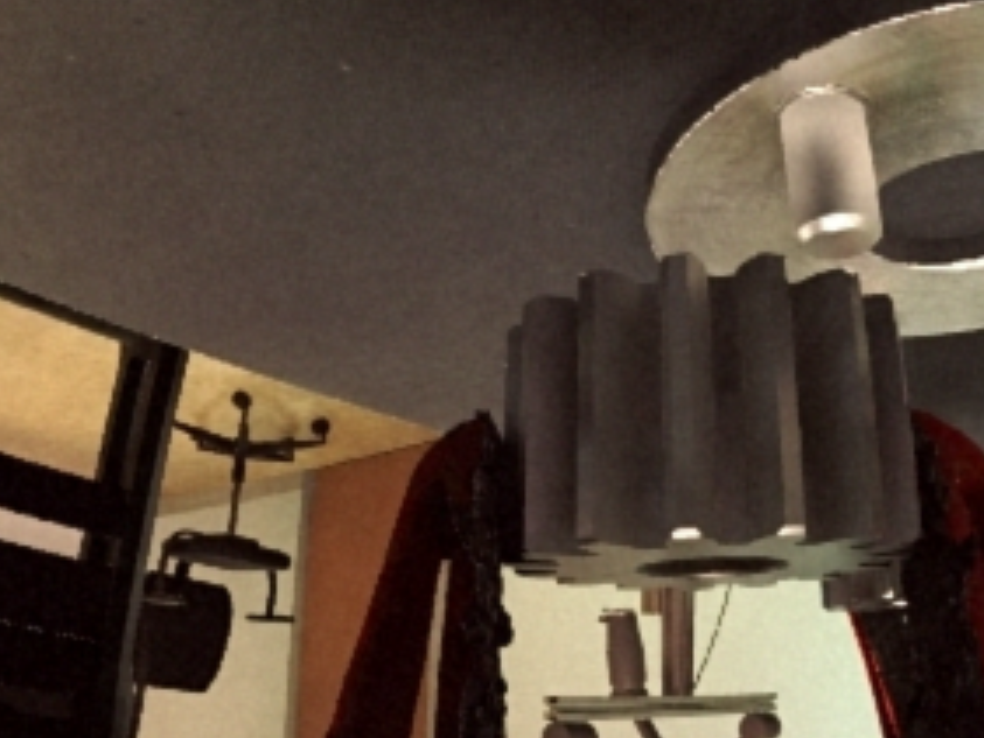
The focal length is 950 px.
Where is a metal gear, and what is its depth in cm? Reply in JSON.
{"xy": [793, 424], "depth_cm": 7.6}
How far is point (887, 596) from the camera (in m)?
0.206
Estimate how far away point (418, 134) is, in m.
0.179
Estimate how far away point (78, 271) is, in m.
0.235
